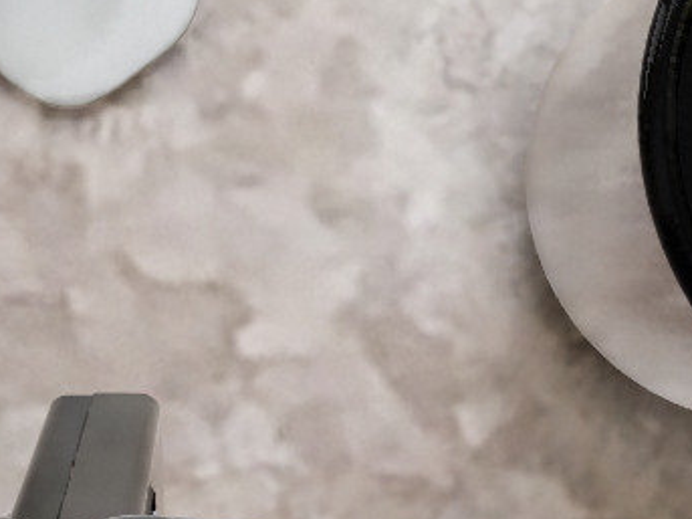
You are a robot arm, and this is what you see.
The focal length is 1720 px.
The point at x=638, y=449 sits 292 mm from the camera.
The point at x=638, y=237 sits 208 mm from the camera.
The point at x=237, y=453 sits 289 mm from the camera.
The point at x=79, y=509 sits 140 mm from the camera.
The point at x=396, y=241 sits 291 mm from the camera.
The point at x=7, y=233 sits 288 mm from the camera.
